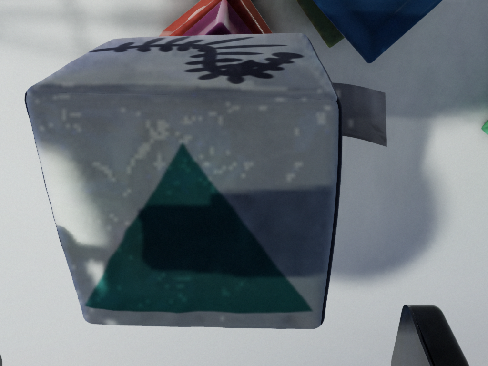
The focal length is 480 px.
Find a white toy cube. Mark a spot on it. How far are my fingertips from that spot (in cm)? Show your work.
Where the fingertips would meet: at (198, 291), depth ≈ 11.4 cm
White toy cube: at (137, 194), depth ≈ 12.4 cm
Ahead = object depth - fingertip depth = 12.4 - 11.4 = 1.0 cm
Right of the fingertips ≈ -1.7 cm
Down from the fingertips ≈ -2.3 cm
Total distance = √(ahead² + right² + down²) = √(1.0² + (-1.7)² + (-2.3)²) = 3.0 cm
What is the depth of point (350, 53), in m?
0.294
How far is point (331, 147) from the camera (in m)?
0.119
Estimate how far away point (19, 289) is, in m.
0.386
